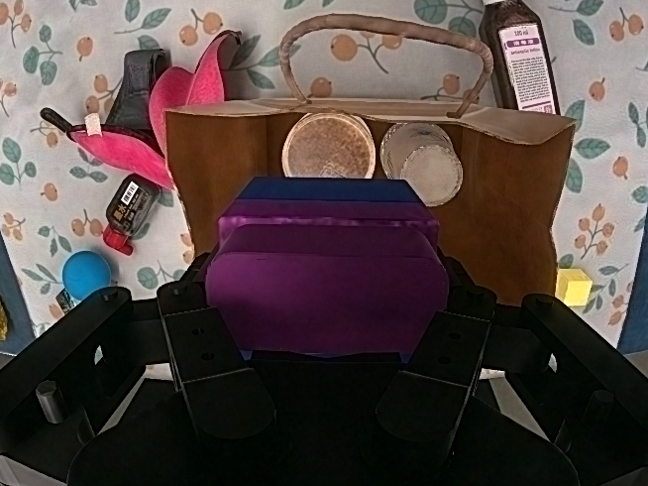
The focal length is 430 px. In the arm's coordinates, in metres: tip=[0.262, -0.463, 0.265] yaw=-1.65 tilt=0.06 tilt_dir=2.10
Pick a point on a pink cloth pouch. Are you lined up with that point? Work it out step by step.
Pink cloth pouch: pixel (140, 92)
Where the gripper would land: (342, 147)
Gap right in the image ≈ -0.204 m
Gap up in the image ≈ 0.051 m
Image right, in the arm's axes = (cos(yaw), sin(yaw)) = (cos(-1.65), sin(-1.65)) = (-0.079, -0.997)
Image up, in the arm's axes = (-sin(yaw), cos(yaw)) = (0.997, -0.079)
Move = gap right × image right + gap up × image up = -0.204 × (-0.079, -0.997) + 0.051 × (0.997, -0.079) = (0.067, 0.199) m
New position = tip + move = (0.262, -0.463) + (0.067, 0.199) = (0.329, -0.264) m
Distance to move = √(0.067² + 0.199²) = 0.210 m
Lined up (within 0.02 m)? 0.210 ≥ 0.02, so no
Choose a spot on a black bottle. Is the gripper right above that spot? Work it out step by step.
Black bottle: pixel (133, 201)
Where the gripper would land: (342, 147)
Gap right in the image ≈ -0.229 m
Gap up in the image ≈ -0.068 m
Image right, in the arm's axes = (cos(yaw), sin(yaw)) = (cos(-1.65), sin(-1.65)) = (-0.079, -0.997)
Image up, in the arm's axes = (-sin(yaw), cos(yaw)) = (0.997, -0.079)
Move = gap right × image right + gap up × image up = -0.229 × (-0.079, -0.997) + (-0.068) × (0.997, -0.079) = (-0.050, 0.234) m
New position = tip + move = (0.262, -0.463) + (-0.050, 0.234) = (0.212, -0.229) m
Distance to move = √((-0.050)² + 0.234²) = 0.239 m
Lined up (within 0.02 m)? 0.239 ≥ 0.02, so no
